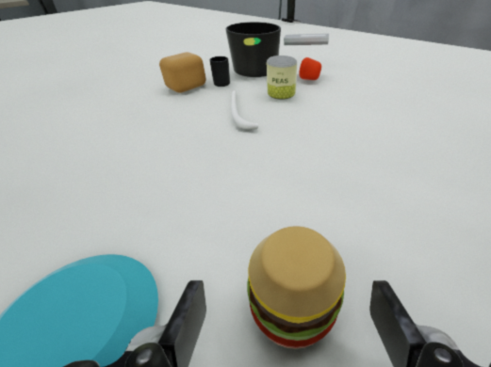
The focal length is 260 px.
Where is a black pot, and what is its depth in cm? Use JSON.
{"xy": [250, 36], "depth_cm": 40.2}
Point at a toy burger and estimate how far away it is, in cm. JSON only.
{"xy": [308, 269], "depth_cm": 11.5}
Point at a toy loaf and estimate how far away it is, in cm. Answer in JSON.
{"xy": [184, 64], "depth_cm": 37.8}
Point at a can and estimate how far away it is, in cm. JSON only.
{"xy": [283, 73], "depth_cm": 35.8}
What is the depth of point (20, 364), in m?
0.128
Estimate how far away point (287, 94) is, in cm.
38.0
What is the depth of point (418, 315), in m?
0.159
